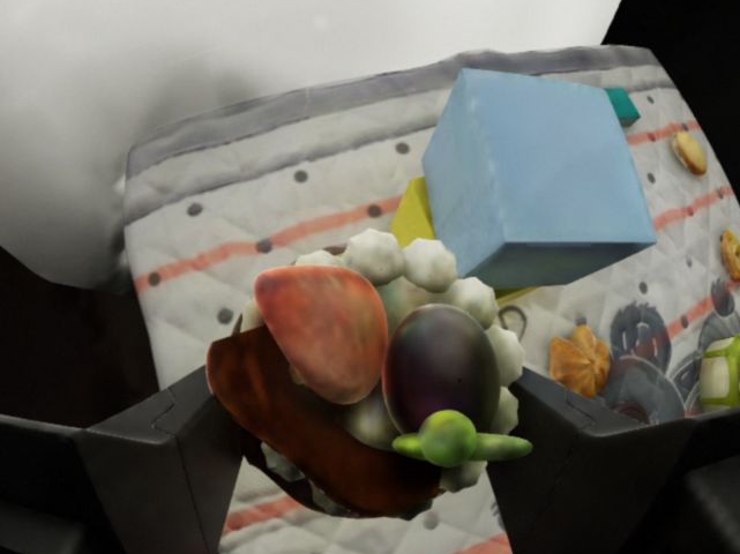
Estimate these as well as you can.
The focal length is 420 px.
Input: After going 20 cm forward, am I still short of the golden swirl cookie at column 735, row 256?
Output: no
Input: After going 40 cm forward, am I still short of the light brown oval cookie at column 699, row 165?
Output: no
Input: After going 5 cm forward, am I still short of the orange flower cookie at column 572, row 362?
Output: yes
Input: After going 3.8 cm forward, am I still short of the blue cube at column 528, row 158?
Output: no
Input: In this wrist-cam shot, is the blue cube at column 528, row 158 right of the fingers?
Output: yes
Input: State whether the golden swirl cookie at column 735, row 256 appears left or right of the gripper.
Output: right
